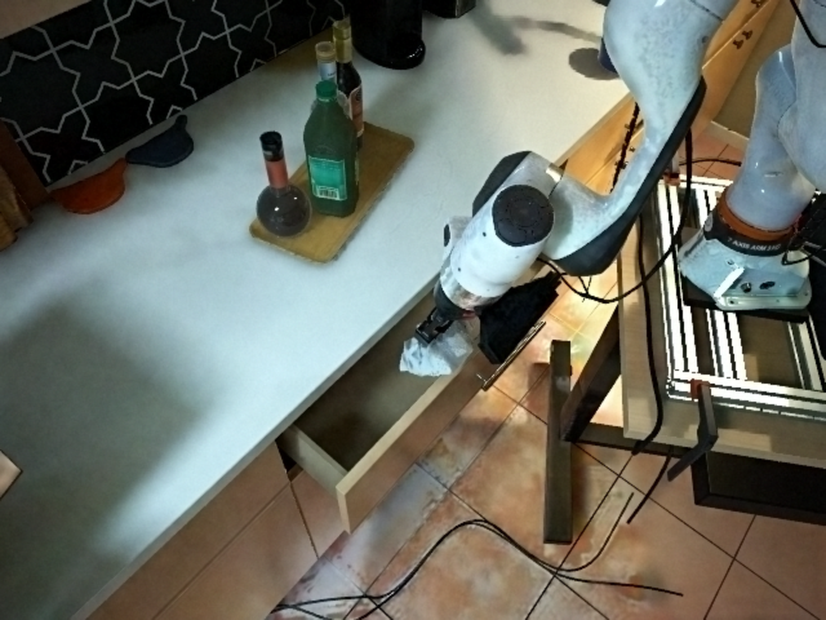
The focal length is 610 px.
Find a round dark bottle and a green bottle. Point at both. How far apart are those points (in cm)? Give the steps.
Round dark bottle: at (282, 196), depth ≈ 97.3 cm
Green bottle: at (327, 156), depth ≈ 95.2 cm
Difference in the image plane ≈ 9.6 cm
Depth difference = 97.3 - 95.2 = 2.1 cm
Total distance = sqrt(difference in the image plane^2 + depth difference^2) = sqrt(9.6^2 + 2.1^2) = 9.8 cm
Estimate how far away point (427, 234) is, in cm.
105.9
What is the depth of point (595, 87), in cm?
132.3
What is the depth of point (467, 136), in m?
1.213
